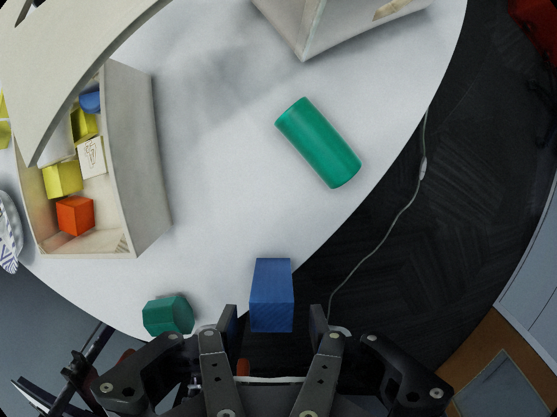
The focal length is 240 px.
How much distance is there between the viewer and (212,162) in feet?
0.58

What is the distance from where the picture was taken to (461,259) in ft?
3.28

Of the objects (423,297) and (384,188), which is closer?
(384,188)

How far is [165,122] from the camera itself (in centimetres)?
16.5

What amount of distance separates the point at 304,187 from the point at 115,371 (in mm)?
169

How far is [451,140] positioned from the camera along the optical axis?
82.1cm

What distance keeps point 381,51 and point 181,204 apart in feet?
0.68

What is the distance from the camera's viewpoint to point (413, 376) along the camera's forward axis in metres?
0.07

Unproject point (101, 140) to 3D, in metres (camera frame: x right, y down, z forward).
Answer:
(-0.133, -0.051, 0.138)

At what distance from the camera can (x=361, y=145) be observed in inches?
6.75

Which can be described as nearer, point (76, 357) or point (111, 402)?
point (111, 402)

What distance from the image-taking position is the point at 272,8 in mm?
116

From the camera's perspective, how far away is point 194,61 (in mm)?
151

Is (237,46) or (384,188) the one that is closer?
(237,46)

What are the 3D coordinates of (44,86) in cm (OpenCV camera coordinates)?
(-7.0, -3.7, 3.9)

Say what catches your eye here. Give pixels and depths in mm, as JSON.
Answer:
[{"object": "blue block", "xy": [272, 277], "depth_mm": 169}, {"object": "green cylinder", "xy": [328, 141], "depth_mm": 144}, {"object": "yellow block", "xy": [70, 176], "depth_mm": 158}, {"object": "red block", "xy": [76, 207], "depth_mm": 156}, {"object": "dark green block", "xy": [169, 314], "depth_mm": 183}]

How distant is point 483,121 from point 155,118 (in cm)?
130.5
